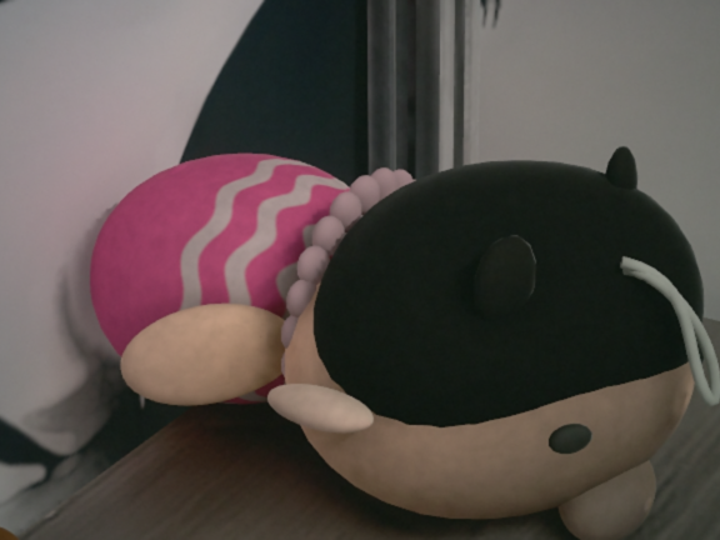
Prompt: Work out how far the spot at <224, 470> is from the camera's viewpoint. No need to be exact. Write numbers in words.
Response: sixty-one centimetres

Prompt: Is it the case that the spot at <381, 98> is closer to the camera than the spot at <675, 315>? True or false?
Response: false

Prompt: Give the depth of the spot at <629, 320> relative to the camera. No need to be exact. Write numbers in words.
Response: fifty-four centimetres

